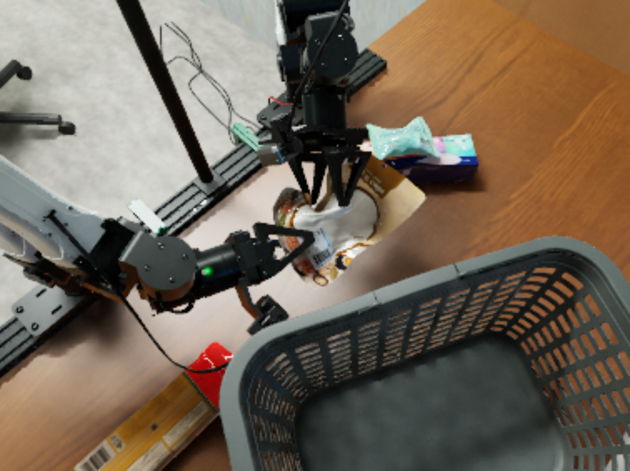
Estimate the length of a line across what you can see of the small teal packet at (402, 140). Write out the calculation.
Actual span ≈ 11.1 cm
Endpoints: (371, 146), (431, 136)
Span in pixels = sqrt((431 - 371)^2 + (146 - 136)^2) = 61 px
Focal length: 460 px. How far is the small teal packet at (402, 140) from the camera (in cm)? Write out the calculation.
Distance = focal length * actual span / span in pixels = 460 * 11.1 / 61 = 83.7 cm
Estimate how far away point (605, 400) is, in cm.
71.9
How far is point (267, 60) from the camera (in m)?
2.001
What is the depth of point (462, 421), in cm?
67.0
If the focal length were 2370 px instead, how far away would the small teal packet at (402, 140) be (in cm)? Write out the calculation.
Distance = focal length * actual span / span in pixels = 2370 * 11.1 / 61 = 431.3 cm
